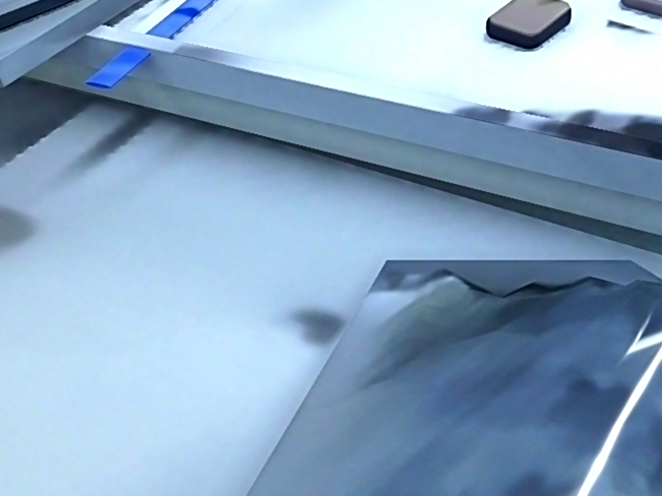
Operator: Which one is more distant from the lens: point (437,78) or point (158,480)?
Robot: Point (437,78).
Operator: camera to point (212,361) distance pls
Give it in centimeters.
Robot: 46.8 cm.
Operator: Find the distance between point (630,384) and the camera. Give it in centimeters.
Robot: 36.9 cm.
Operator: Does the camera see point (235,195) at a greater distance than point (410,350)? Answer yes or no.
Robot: Yes.
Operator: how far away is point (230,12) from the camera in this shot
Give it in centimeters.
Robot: 63.3 cm.
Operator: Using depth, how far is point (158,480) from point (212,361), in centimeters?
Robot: 7.0 cm.
